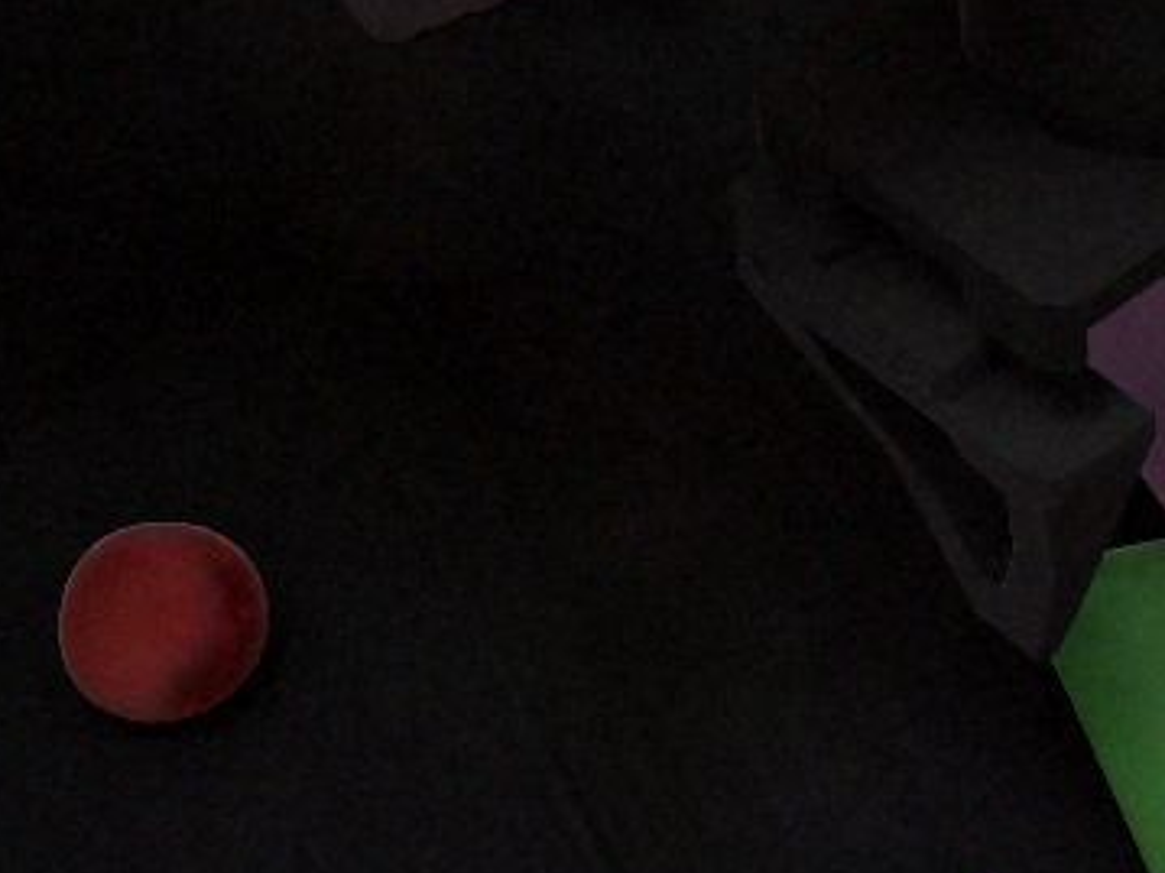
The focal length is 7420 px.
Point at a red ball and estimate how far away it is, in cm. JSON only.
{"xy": [134, 602], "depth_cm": 115.9}
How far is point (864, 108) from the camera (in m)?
1.02
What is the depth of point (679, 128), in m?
1.26
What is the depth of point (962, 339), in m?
1.02
